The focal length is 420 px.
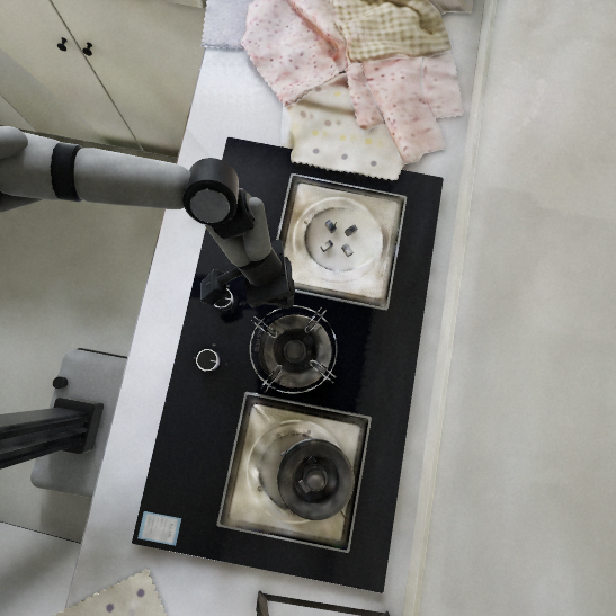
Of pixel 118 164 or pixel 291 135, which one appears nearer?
pixel 118 164

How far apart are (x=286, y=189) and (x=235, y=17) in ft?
1.288

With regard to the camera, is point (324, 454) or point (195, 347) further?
point (195, 347)

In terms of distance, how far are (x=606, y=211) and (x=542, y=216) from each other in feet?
0.380

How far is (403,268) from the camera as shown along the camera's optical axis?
79.5 cm

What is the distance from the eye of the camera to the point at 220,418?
73.0 centimetres

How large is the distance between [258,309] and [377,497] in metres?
0.387

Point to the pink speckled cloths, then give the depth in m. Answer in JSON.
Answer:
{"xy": [390, 88], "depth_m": 0.839}

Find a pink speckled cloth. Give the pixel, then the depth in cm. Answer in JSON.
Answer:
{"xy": [293, 16], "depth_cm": 87.4}

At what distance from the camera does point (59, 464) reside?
1.365m

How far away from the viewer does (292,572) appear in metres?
0.694

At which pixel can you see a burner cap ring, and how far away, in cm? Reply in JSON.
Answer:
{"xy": [295, 340], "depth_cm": 73.7}

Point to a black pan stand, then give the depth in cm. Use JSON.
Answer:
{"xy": [261, 601], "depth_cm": 67.0}

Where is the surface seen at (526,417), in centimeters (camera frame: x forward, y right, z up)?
(48.3, 24.7, -12.4)

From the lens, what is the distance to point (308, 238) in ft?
2.580

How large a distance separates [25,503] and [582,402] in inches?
72.00

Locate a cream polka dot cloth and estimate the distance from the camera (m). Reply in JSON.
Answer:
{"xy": [330, 125], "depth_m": 0.844}

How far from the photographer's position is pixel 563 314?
45.4cm

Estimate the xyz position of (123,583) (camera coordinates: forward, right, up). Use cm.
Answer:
(68.1, -30.6, -45.8)

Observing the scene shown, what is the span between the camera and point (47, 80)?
1288mm

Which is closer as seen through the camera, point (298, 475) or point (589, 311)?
point (589, 311)

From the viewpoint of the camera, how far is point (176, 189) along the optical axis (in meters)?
0.484
